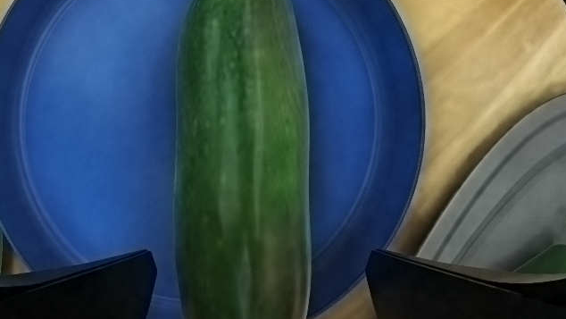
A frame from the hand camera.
From where the picture was taken, the green vegetable at pixel (220, 57) is about 9.7cm away.
The distance separating the point at (370, 156) from the fingertips is 6.5cm.
The approach depth from the fingertips to the point at (82, 55) is about 6.5cm.
Looking down the gripper's axis, the fingertips are behind the point at (553, 199) by 3.5cm.
Taken left-right from the claw, the green vegetable at pixel (220, 57) is located 1.2cm left.
